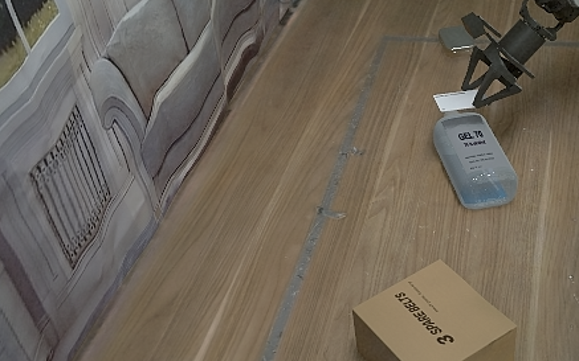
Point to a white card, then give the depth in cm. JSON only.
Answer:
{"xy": [443, 102], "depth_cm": 132.6}

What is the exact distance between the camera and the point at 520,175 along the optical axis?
133.4 cm

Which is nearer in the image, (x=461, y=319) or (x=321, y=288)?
(x=461, y=319)

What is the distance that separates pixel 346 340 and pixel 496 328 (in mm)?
224

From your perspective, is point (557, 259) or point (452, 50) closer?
point (557, 259)

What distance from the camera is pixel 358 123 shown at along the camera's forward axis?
1513 millimetres

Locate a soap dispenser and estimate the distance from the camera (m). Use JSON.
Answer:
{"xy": [477, 183], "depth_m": 1.236}

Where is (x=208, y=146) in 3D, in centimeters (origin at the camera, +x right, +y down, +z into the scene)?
(-15.6, -6.7, 152.1)

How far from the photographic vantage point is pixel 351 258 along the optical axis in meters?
1.236

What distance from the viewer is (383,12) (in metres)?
1.846

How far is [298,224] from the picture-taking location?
4.313ft

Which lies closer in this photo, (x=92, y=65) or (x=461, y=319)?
(x=461, y=319)

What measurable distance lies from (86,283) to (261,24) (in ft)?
2.651

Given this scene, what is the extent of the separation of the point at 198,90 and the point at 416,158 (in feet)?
1.354

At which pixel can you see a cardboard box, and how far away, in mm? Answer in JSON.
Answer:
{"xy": [440, 339], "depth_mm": 983}

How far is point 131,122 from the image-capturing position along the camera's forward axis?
1.232 metres

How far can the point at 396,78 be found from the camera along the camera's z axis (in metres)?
1.618

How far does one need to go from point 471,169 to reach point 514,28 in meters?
0.245

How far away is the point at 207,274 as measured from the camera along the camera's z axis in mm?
1253

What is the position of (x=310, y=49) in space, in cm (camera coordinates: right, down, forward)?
(4.8, -29.5, 175.6)
